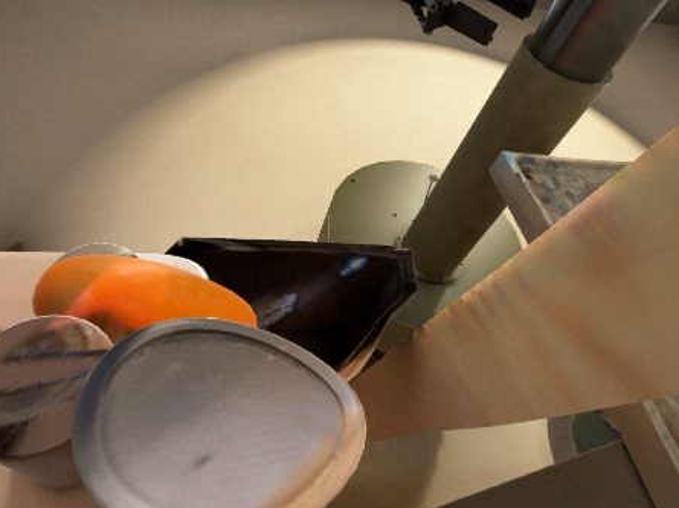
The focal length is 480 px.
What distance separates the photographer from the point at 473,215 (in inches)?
42.26

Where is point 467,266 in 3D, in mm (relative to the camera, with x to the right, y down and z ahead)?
(337, 30, 1335)

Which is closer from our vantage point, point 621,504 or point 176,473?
point 176,473

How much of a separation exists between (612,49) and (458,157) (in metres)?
0.333

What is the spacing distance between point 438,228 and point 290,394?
0.945 m

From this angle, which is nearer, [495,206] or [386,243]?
[495,206]

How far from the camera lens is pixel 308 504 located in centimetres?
21.2

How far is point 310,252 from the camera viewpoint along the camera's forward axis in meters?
0.727

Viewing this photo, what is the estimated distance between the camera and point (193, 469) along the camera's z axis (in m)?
0.210

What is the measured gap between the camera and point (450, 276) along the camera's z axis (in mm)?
1284

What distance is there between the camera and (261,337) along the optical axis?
251 mm

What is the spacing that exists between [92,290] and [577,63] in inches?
30.72

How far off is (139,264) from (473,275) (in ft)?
3.467

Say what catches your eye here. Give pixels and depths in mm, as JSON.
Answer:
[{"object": "grey round container", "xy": [243, 472], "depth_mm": 214}]

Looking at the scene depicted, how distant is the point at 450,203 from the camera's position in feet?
3.545

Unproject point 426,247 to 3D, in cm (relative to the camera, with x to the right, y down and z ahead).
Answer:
(20.8, -1.7, 120.2)

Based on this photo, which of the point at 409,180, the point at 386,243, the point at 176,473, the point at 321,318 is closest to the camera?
the point at 176,473

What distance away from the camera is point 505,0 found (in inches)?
21.56
